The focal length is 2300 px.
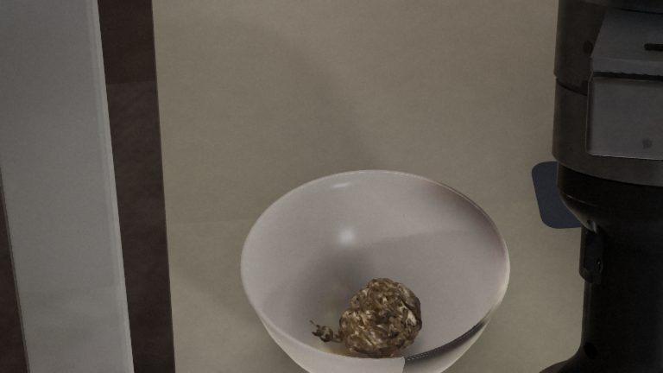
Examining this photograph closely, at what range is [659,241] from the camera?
0.696 m

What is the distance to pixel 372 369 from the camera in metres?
0.956

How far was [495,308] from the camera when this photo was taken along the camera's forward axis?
3.188ft

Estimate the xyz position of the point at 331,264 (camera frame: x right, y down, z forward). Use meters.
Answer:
(0.000, 0.035, 1.041)

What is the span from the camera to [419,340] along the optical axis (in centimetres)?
101.9

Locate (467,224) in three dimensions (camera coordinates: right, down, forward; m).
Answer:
(0.060, 0.017, 1.021)

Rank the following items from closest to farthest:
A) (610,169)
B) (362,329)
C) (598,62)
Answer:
1. (598,62)
2. (610,169)
3. (362,329)

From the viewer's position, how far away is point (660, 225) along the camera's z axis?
689 millimetres

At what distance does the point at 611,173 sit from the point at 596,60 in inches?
2.76

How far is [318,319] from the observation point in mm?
1027

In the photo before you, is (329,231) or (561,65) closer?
(561,65)

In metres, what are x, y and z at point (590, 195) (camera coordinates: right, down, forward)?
(0.079, 0.003, 0.698)

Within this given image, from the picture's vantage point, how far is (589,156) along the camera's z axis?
2.276 ft

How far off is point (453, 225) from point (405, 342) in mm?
59

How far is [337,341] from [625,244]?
325mm

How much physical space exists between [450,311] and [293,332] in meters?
0.071

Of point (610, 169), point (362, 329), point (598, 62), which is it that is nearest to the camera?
point (598, 62)

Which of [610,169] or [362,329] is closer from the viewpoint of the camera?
[610,169]

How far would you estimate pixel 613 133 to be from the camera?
63.0 centimetres

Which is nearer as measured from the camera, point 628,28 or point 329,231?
point 628,28

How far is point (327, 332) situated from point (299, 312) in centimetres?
1.5

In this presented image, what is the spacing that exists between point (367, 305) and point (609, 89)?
405 mm

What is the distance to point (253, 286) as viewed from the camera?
3.260 ft
